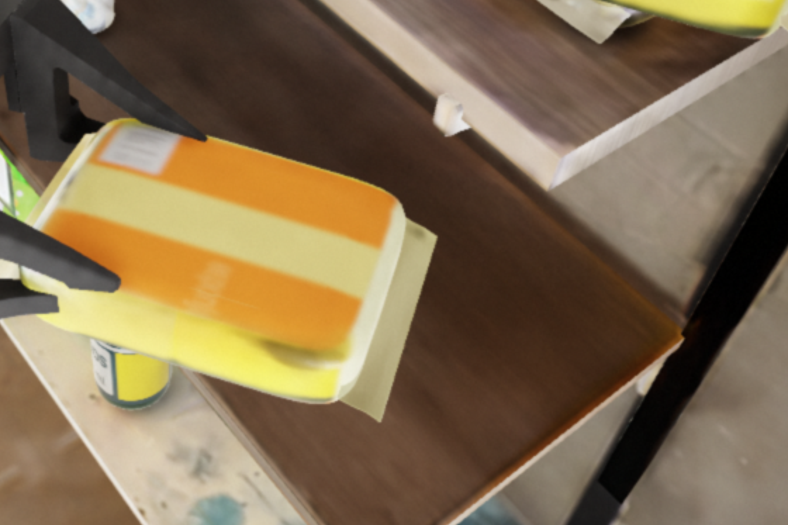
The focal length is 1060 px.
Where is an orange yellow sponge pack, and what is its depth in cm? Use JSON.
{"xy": [276, 280], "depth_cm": 33.4}
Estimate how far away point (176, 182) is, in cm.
35.6
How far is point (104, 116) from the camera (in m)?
0.831
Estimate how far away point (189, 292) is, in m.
0.327
